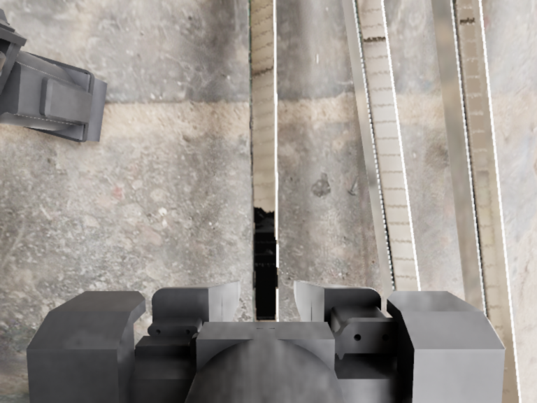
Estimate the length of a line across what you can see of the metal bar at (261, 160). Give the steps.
Physical size ~ 2.1 cm
Edge pixels: (249, 161), (277, 160)
Apparent size = sqrt((277 - 249)**2 + (161 - 160)**2) = 28 px
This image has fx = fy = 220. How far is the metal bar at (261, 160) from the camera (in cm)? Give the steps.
Distance from the camera = focal length * physical size / apparent size = 220 * 2.1 / 28 = 16.5 cm
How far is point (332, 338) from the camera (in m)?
0.08
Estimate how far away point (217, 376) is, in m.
0.07
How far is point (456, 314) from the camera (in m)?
0.09
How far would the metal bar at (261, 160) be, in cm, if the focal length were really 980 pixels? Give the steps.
Distance from the camera = focal length * physical size / apparent size = 980 * 2.1 / 28 = 73.5 cm
